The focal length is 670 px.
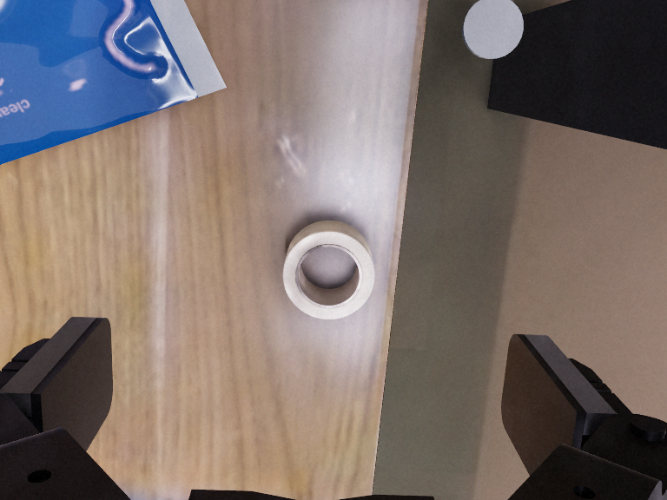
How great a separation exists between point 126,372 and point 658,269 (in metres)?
1.131

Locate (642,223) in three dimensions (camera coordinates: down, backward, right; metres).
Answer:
(-0.047, -1.197, 0.551)

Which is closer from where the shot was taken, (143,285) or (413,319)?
(143,285)

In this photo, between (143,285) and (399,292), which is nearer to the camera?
(143,285)

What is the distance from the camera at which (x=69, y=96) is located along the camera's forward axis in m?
0.287

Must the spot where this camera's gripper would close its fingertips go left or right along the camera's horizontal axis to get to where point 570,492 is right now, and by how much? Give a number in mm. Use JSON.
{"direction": "right", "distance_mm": 32}

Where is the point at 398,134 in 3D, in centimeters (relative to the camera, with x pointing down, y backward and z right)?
(-5.1, -29.6, 2.9)

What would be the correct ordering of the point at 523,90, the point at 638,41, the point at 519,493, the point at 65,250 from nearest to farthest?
1. the point at 519,493
2. the point at 65,250
3. the point at 638,41
4. the point at 523,90

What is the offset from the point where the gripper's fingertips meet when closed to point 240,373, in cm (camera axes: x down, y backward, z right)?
(3.6, -17.4, -4.0)

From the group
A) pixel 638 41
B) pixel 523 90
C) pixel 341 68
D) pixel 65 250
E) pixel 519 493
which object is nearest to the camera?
pixel 519 493

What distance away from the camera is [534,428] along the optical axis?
12.8 cm

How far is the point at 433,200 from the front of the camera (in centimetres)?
118.5

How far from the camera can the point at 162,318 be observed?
1.042 feet

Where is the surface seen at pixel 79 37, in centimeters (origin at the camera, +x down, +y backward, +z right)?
(-8.9, -28.1, -10.6)

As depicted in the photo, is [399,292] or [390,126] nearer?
[390,126]

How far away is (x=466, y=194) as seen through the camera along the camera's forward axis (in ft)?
3.878

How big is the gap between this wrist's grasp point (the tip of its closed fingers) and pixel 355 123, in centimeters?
16.5

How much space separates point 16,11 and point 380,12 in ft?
0.496

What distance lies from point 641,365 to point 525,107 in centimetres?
62.7

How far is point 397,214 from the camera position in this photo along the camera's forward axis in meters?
0.305

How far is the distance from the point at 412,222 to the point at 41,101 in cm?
94.6

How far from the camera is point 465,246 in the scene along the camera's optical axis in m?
1.207

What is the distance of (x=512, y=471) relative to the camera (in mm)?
1325

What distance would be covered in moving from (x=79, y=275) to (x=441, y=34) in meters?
0.931

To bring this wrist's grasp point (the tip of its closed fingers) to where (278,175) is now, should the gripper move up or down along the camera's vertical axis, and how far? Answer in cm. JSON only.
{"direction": "up", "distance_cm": 5.7}

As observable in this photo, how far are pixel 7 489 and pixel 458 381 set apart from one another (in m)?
1.253

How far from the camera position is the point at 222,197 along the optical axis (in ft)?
0.994
